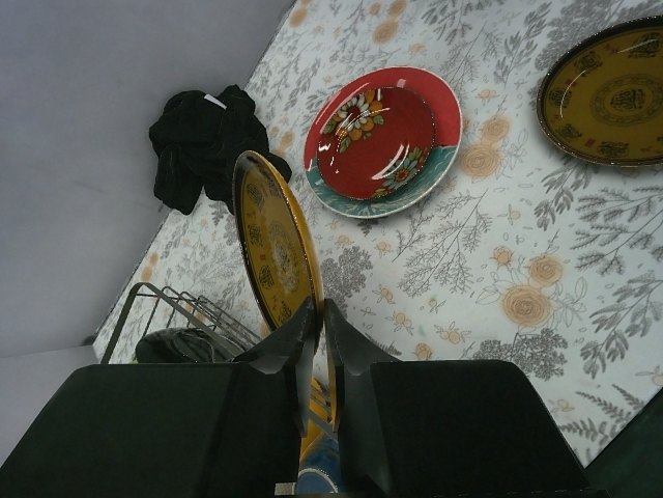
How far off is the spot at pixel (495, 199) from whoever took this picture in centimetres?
28.1 centimetres
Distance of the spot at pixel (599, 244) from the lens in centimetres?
23.8 centimetres
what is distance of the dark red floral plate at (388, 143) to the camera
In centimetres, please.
32.8 centimetres
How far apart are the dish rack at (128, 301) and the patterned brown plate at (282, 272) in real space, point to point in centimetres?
30.1 centimetres
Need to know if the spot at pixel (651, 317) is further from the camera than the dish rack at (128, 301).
nope
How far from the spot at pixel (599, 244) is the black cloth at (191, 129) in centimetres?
58.7 centimetres
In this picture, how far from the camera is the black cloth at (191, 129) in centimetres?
43.5 centimetres
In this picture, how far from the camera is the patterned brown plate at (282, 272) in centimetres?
19.7 centimetres
